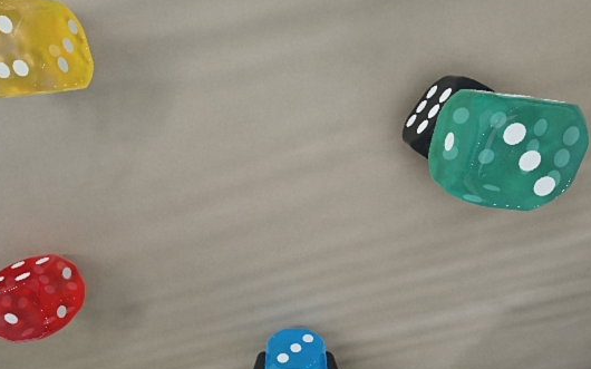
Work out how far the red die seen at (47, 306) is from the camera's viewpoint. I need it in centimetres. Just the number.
7
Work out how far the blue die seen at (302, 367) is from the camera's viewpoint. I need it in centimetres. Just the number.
7
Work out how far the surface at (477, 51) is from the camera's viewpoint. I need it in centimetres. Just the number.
6
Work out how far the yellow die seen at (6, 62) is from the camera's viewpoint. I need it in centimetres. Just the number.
5
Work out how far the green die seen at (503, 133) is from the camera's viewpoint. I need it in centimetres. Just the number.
4
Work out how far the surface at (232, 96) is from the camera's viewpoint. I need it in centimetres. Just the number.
7
